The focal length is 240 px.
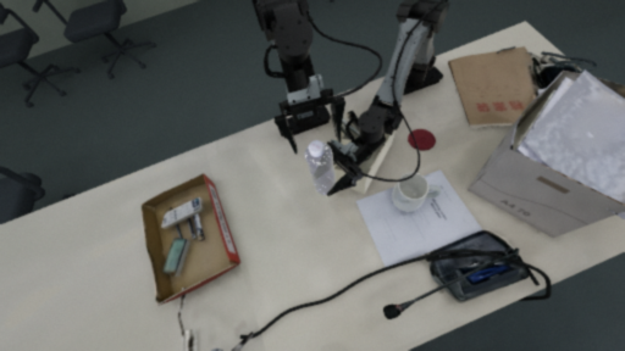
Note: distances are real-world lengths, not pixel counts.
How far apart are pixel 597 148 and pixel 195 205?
105.2 centimetres

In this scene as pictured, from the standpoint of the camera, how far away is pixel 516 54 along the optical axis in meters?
0.948

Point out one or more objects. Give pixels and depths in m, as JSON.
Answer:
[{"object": "white paper sheet", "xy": [425, 234], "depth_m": 0.690}, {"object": "green eraser", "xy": [173, 261], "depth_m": 0.720}, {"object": "greyish cardboard box", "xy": [574, 204], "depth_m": 0.531}, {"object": "clear plastic bottle", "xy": [325, 174], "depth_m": 0.516}]

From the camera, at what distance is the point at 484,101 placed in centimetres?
86.5

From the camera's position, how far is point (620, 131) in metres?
0.546

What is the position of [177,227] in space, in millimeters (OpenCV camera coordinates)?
(-447, 172, 797)

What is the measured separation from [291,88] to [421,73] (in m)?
0.643

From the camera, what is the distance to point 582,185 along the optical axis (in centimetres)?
49.0

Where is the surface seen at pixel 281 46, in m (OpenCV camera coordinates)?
(-0.045, -0.188, 0.351)

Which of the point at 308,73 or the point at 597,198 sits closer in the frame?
the point at 308,73

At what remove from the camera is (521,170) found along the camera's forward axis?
0.560 metres

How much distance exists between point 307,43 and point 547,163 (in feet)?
1.886

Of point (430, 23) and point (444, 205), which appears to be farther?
point (444, 205)

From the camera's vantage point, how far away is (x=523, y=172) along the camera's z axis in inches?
22.15

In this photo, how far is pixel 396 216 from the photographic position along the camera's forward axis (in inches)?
28.56

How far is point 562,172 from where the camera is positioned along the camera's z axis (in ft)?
1.710

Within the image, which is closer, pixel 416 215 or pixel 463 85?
pixel 416 215

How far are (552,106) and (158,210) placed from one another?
3.899 ft
